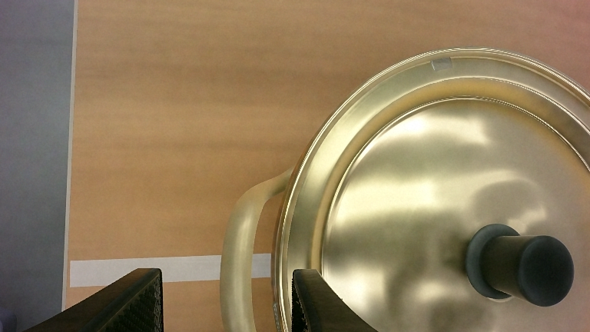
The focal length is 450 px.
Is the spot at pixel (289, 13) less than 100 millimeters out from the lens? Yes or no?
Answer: No
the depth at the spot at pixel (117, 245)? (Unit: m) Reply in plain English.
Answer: The spot at pixel (117, 245) has a depth from the camera of 0.210 meters.
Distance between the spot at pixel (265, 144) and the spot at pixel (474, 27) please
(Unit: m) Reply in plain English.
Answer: Measured point to point, the spot at pixel (265, 144) and the spot at pixel (474, 27) are 0.146 meters apart.
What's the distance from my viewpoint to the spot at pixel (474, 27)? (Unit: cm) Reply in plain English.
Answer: From the viewpoint of this photo, the spot at pixel (474, 27) is 27.0 centimeters away.
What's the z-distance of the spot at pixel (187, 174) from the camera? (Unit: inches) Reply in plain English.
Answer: Along the camera's viewing axis, the spot at pixel (187, 174) is 8.7 inches out.
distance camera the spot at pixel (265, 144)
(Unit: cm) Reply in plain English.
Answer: Seen from the camera, the spot at pixel (265, 144) lies at a depth of 23.2 centimeters.
